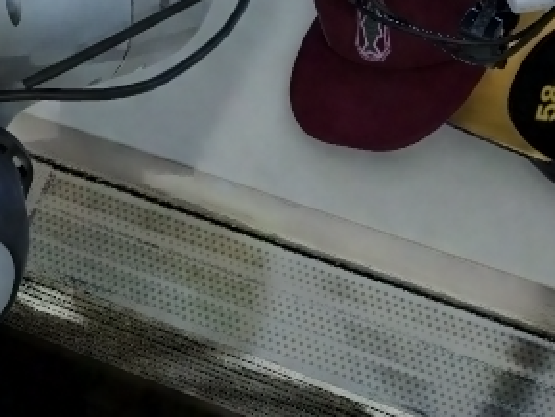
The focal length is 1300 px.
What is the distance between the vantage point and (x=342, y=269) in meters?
1.295

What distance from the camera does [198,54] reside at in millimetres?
643

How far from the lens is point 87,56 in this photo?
583mm

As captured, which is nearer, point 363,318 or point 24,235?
point 24,235

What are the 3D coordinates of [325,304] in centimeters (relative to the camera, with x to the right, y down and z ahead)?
(4.8, 9.5, 128.4)

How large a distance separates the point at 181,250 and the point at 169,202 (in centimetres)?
5.6

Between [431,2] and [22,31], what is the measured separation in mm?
556

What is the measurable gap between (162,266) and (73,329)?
318mm

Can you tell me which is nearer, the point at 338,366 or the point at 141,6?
the point at 141,6

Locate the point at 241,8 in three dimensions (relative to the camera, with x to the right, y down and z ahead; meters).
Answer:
(-0.019, -0.104, 0.673)

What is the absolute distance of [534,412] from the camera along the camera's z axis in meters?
1.215

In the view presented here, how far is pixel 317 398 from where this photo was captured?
1.359 meters

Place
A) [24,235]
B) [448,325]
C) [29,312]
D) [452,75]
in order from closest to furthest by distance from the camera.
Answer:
[24,235]
[452,75]
[448,325]
[29,312]

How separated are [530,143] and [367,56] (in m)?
0.161

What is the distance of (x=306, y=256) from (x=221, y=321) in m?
0.107

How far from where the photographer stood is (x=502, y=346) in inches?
48.93

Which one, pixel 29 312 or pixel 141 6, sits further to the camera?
pixel 29 312

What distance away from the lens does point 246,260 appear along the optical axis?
131.3cm

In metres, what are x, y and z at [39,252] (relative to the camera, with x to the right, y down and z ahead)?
(-0.246, 0.046, 1.349)

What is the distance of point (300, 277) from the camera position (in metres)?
1.298

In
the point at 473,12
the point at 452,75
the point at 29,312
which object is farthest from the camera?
the point at 29,312

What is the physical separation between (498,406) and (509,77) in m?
0.314

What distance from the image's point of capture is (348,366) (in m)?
1.257
